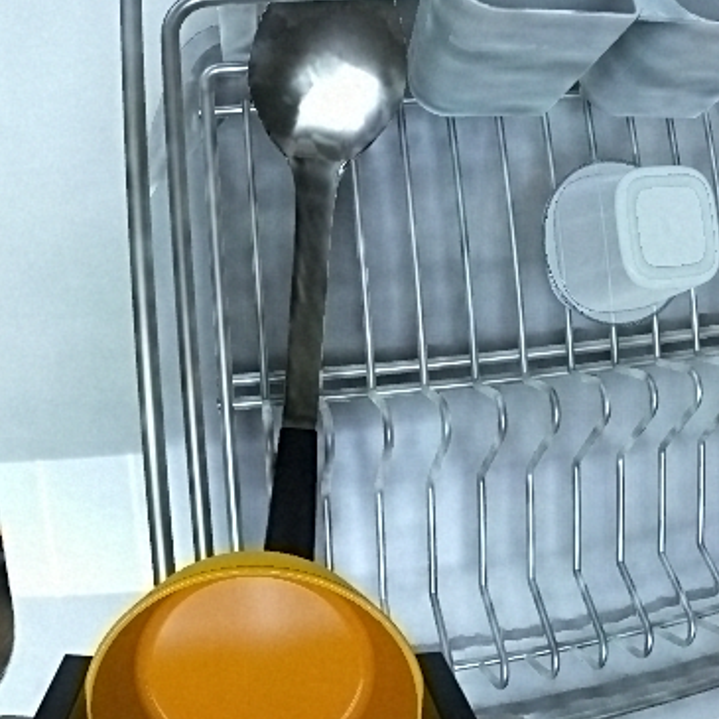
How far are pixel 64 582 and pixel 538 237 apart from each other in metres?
0.285

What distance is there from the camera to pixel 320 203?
0.324 meters

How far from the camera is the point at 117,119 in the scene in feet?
1.112

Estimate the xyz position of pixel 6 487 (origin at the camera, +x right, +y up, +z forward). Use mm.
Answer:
(-166, -65, 338)

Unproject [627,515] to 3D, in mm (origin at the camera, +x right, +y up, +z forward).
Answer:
(139, -82, 379)

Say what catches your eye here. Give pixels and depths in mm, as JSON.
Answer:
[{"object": "serving spoon", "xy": [312, 69], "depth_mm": 315}, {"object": "translucent plastic cup", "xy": [593, 233], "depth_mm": 298}]

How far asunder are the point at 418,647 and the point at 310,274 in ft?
0.632

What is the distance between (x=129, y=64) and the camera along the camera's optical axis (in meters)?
0.218

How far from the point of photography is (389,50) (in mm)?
309

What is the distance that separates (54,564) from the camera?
1.127ft

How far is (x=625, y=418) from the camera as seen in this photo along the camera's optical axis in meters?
0.377

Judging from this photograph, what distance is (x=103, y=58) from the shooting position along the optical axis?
336 mm

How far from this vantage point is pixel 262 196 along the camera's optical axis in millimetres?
348
